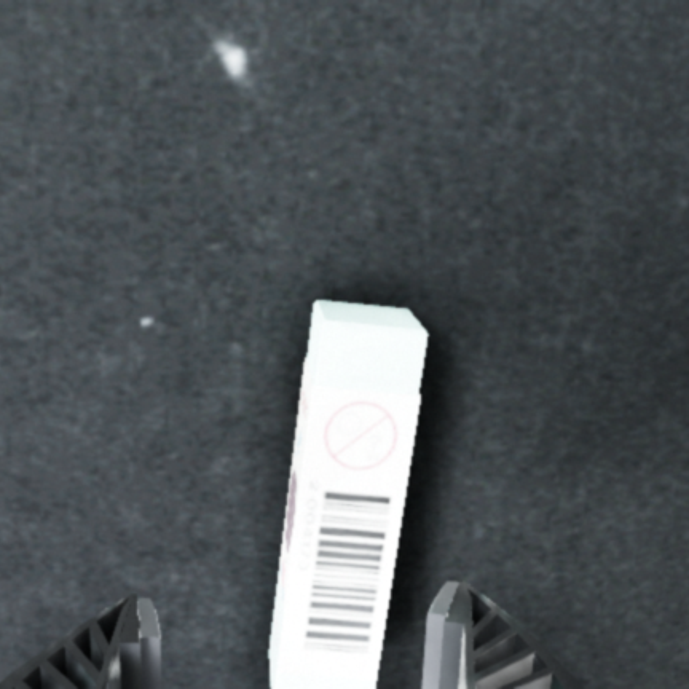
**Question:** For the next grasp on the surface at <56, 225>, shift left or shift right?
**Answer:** left

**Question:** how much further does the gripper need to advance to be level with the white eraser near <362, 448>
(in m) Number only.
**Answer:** 0.017

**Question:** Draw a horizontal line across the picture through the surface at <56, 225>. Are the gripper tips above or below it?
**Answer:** below

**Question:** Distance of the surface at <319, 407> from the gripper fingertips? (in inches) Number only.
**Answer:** 1.1

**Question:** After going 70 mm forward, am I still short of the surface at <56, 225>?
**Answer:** no

